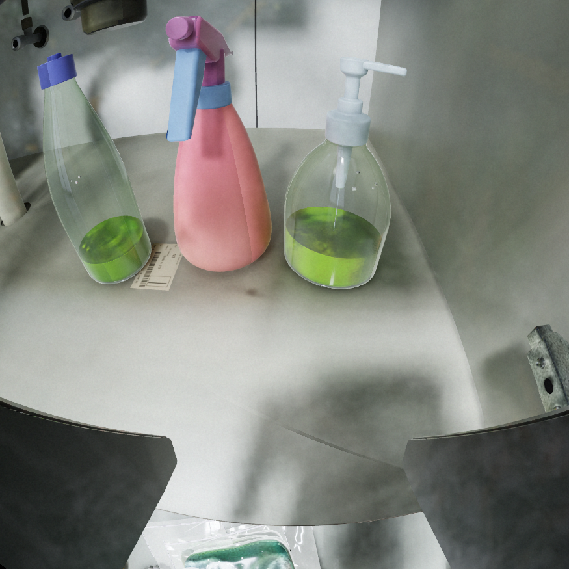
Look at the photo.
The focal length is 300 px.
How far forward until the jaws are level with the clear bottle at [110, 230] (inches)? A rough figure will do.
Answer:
5 inches
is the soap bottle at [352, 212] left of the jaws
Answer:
no
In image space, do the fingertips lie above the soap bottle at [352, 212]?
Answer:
no
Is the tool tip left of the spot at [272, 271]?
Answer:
no
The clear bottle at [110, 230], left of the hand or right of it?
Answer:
left
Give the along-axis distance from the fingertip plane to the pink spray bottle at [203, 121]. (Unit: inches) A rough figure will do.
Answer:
5 inches
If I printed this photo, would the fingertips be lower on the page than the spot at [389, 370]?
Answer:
yes
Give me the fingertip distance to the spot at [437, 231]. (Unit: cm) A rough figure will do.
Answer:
24 centimetres
